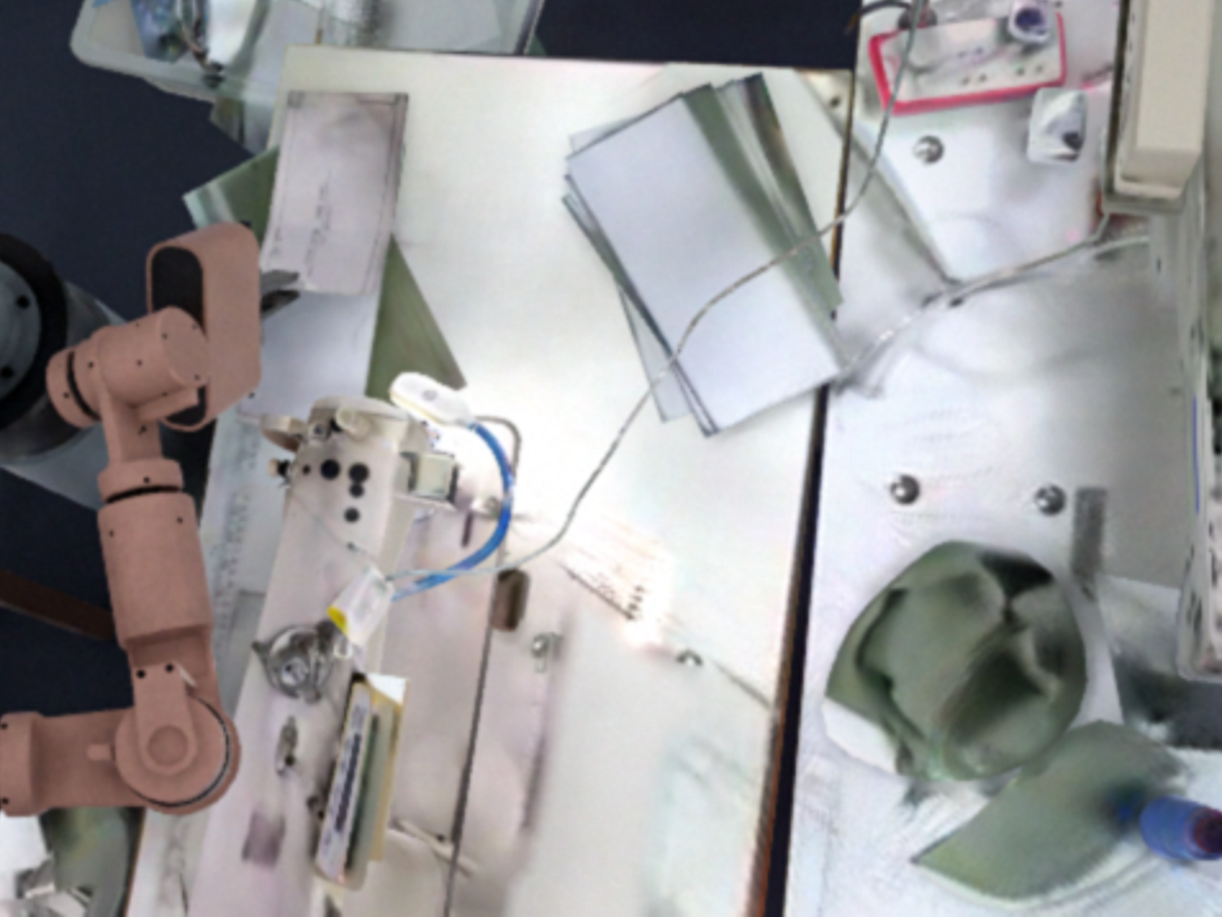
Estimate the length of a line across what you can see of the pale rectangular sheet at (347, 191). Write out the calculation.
Physical size ≈ 11.9 cm
Edge pixels: (274, 181), (395, 198)
Size in pixels = √((395 - 274)² + (198 - 181)²) = 122 px
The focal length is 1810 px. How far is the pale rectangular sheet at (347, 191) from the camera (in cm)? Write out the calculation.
Depth = focal length · physical size / size in pixels = 1810 · 11.9 / 122 = 176.5 cm
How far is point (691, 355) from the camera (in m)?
1.583
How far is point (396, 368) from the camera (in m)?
1.649
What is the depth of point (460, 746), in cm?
156.6
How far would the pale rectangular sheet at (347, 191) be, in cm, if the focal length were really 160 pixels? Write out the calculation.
Depth = focal length · physical size / size in pixels = 160 · 11.9 / 122 = 15.6 cm
